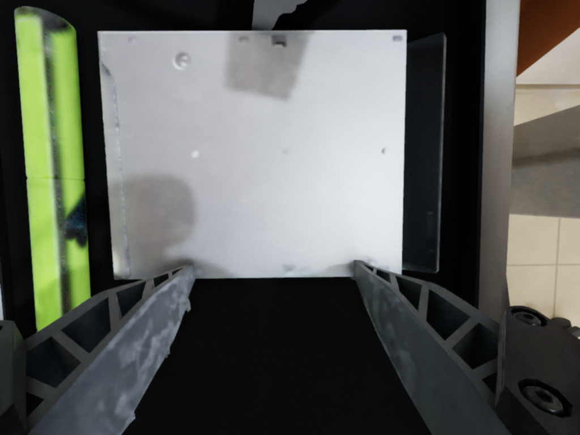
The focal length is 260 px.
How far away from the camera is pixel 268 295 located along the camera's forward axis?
4.98 inches

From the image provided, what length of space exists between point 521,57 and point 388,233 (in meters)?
0.228

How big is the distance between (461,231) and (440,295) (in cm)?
6.2

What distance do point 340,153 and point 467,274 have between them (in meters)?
0.081

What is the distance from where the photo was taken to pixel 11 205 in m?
0.119

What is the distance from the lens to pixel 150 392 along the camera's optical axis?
128mm

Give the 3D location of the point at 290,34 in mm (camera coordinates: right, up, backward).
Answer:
(0, 75, -106)

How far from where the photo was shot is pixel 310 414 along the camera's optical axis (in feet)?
0.430

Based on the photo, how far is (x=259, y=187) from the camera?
0.110 m

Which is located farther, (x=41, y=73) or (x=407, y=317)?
(x=41, y=73)

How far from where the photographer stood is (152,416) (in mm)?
129

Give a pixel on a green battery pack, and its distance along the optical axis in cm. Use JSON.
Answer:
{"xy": [66, 226], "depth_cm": 10.9}

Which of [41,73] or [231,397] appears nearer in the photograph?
[41,73]

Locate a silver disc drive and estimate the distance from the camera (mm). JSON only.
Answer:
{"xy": [319, 172], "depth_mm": 110}

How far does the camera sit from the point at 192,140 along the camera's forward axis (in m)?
0.108

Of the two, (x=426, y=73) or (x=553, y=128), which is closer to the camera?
(x=426, y=73)

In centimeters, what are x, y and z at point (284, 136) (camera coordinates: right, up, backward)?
(-0.2, 3.4, -10.9)

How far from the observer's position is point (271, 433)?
13.1cm

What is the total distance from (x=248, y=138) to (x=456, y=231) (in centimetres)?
10.6
